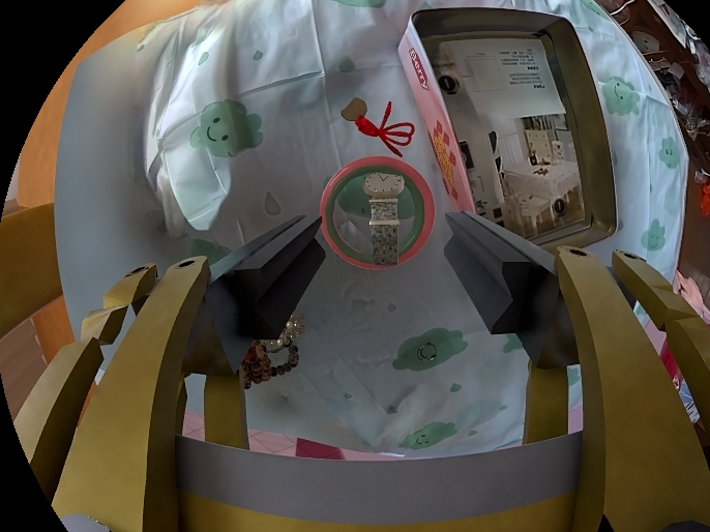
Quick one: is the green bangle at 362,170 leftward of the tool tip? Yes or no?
yes
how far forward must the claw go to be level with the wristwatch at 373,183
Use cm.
5.5 centimetres
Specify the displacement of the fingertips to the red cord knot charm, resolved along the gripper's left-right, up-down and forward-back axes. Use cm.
left by 1.9 centimetres, up by 7.9 centimetres, forward by 8.5 centimetres
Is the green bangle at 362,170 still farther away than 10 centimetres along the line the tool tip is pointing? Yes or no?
no
